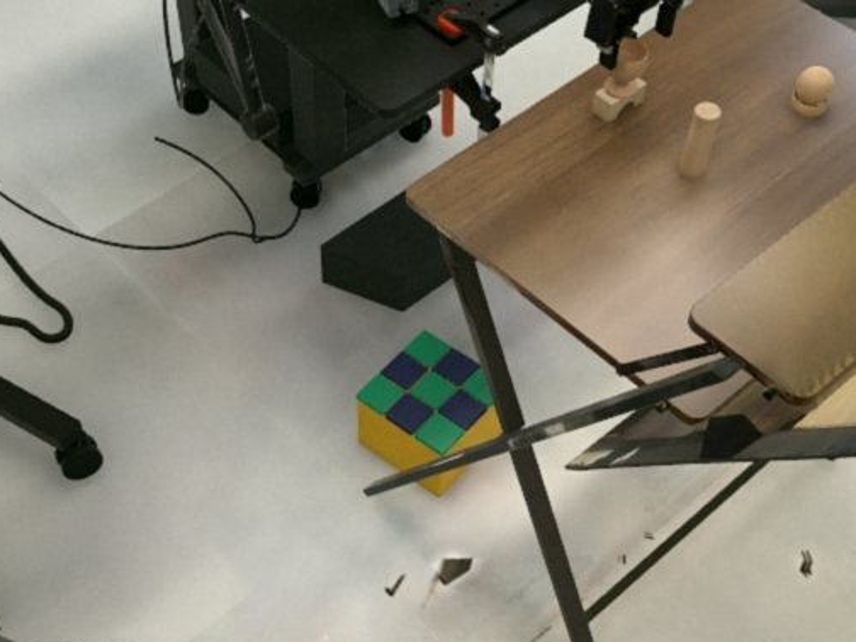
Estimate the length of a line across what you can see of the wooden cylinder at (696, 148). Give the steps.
Real size: about 9.1 cm
Edges: (689, 176), (709, 103)
Size in the image = sqrt((709 - 689)^2 + (176 - 103)^2) = 76 px
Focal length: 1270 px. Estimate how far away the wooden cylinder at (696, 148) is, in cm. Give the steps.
Distance from the camera = focal length * real size / size in the image = 1270 * 9.1 / 76 = 152.1 cm
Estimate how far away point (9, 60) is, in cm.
276.6
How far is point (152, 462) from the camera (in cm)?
214.0
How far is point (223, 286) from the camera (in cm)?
236.4
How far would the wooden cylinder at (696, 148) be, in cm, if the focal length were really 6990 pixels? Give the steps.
Distance from the camera = focal length * real size / size in the image = 6990 * 9.1 / 76 = 837.0 cm
